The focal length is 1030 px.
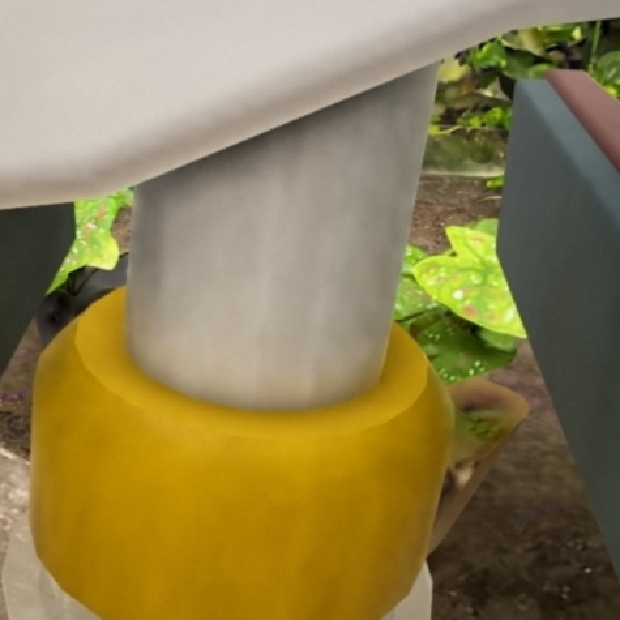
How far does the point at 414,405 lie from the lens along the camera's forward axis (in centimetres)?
6.6

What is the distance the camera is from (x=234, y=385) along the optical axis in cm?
6.2

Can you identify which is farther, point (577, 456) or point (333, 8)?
point (577, 456)

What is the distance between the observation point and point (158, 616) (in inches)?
2.48

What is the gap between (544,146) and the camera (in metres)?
0.09

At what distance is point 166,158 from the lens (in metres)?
0.05

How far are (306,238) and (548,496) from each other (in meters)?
0.84

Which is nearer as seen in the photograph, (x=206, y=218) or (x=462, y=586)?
(x=206, y=218)

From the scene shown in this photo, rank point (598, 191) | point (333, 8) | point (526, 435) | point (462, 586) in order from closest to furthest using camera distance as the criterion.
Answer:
point (333, 8) → point (598, 191) → point (462, 586) → point (526, 435)

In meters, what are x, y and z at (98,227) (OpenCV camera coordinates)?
(-0.170, -0.066, 0.838)

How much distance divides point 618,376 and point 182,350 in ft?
0.09

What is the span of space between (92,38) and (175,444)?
0.077 feet

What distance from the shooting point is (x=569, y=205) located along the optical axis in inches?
3.17

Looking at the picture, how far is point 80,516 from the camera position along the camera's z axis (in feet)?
0.21

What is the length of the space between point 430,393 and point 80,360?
2.3 cm

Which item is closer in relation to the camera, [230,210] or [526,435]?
[230,210]

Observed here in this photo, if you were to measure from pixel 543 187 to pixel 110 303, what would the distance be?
40 mm

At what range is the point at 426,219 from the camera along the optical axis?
1514 millimetres

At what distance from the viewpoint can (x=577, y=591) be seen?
760 millimetres

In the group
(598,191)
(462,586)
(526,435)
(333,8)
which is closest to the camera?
(333,8)

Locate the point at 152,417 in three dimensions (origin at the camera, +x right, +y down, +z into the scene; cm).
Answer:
(-0.9, 0.6, 6.1)

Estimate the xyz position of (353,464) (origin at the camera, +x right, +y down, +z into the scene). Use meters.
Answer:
(0.003, 0.009, 0.062)
